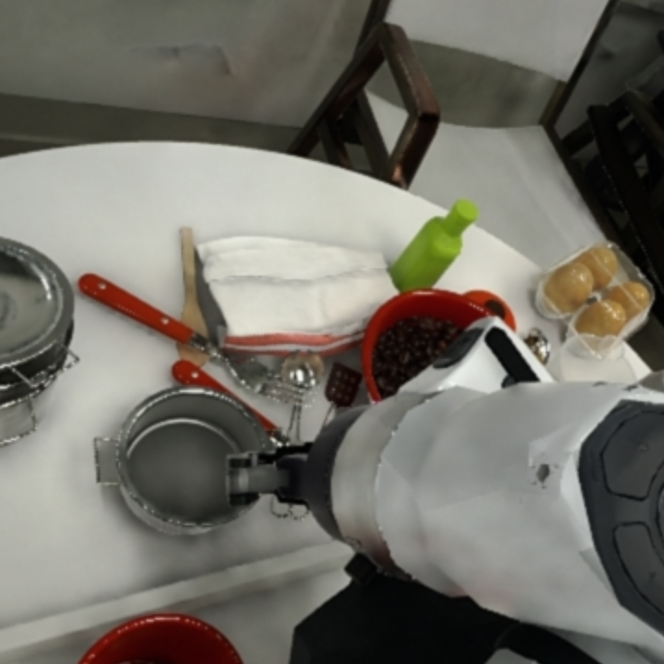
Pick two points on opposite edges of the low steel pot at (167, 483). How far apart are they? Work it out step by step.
Actual span ≈ 9.9 cm
Edge pixels: (142, 521), (226, 392)
Span in the image = √((226 − 142)² + (521 − 392)²) = 154 px
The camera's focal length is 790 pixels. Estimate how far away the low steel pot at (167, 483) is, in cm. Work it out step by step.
Depth = focal length × actual span / span in the image = 790 × 9.9 / 154 = 50.8 cm
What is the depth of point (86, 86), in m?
1.429
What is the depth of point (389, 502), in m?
0.314
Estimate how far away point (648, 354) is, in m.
2.020
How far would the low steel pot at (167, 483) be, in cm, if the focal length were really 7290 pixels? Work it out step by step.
Depth = focal length × actual span / span in the image = 7290 × 9.9 / 154 = 468.6 cm
